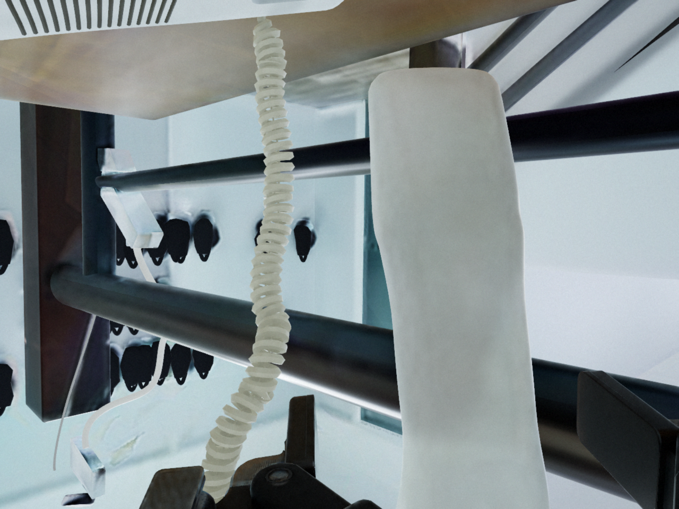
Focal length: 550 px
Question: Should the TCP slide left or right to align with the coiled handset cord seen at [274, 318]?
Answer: The coiled handset cord seen at [274, 318]? left.

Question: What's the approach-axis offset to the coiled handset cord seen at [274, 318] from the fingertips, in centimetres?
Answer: Estimated 5.1 centimetres.

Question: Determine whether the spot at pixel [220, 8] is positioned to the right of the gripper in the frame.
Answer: no

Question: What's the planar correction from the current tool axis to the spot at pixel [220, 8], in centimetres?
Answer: Move the gripper 7.2 centimetres to the left and 12.7 centimetres up.

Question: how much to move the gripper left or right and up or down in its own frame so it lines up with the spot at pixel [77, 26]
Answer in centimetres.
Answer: The in-plane displacement from the gripper axis to the spot at pixel [77, 26] amounts to 11.9 centimetres to the left and 11.7 centimetres up.

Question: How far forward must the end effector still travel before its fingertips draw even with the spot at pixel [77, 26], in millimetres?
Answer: About 50 millimetres.

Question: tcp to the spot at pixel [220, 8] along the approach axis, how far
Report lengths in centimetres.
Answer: 6.2 centimetres.

